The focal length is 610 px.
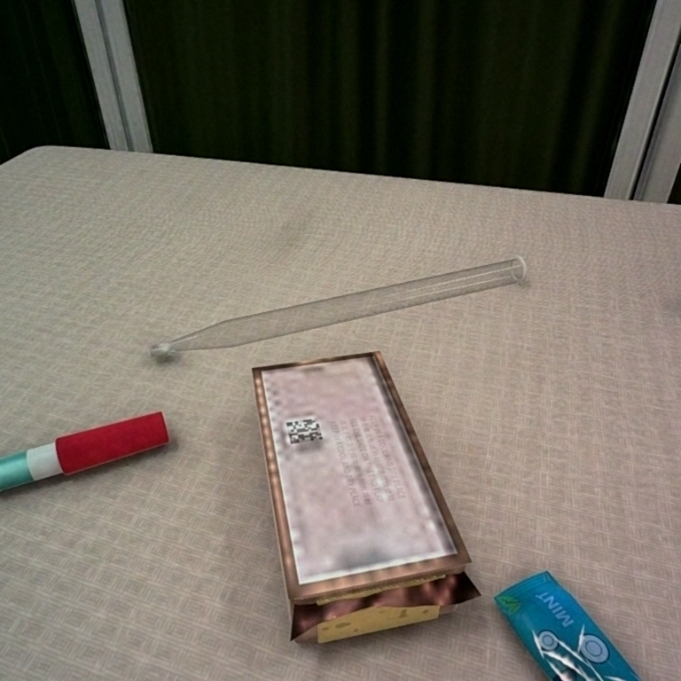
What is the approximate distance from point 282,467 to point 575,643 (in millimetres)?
110

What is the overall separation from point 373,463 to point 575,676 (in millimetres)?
89

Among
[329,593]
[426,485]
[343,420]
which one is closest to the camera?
[329,593]

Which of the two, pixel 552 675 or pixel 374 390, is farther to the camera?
pixel 374 390

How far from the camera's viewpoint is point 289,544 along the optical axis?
193 mm

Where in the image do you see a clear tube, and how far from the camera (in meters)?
[434,288], 0.350 meters

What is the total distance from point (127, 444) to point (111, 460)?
11 millimetres

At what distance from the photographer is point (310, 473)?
217 millimetres

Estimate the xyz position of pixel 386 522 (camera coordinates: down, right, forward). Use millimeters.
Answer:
(60, 15, 200)

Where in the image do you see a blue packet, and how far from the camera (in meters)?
[536,617], 0.197 meters

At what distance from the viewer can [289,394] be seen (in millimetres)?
250

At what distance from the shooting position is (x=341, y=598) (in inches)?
7.24

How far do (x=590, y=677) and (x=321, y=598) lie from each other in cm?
8.4

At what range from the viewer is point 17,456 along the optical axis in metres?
0.244

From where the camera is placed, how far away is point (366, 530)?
198 mm

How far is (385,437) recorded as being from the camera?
9.09 inches

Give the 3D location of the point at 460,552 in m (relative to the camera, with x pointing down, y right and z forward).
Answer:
(0.067, 0.038, 0.191)

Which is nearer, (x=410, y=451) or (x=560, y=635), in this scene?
(x=560, y=635)

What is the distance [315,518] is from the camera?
20.2 centimetres
